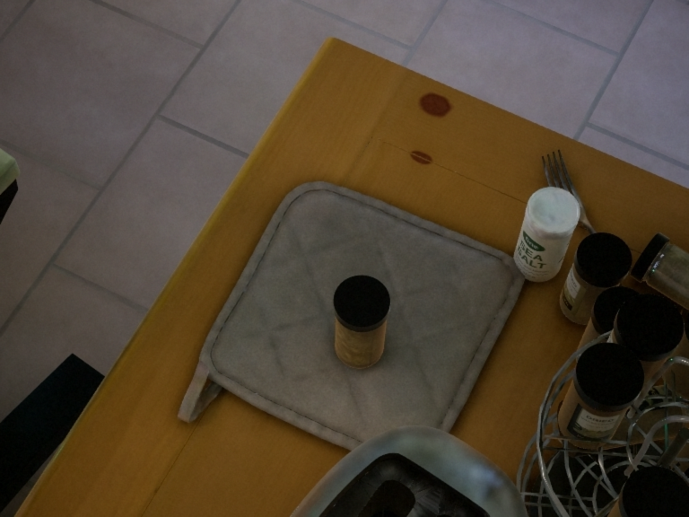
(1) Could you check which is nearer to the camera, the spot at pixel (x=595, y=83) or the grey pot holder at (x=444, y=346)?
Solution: the grey pot holder at (x=444, y=346)
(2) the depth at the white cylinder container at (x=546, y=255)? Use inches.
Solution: approx. 43.6 in
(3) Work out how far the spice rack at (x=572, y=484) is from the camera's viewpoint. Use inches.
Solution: approx. 36.1 in
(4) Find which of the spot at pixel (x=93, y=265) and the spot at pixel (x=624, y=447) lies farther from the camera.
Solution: the spot at pixel (x=93, y=265)
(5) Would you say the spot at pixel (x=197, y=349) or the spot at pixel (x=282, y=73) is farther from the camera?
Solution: the spot at pixel (x=282, y=73)
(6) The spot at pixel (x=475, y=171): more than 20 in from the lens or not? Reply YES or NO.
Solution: YES
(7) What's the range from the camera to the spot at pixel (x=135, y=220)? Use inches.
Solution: approx. 85.5 in
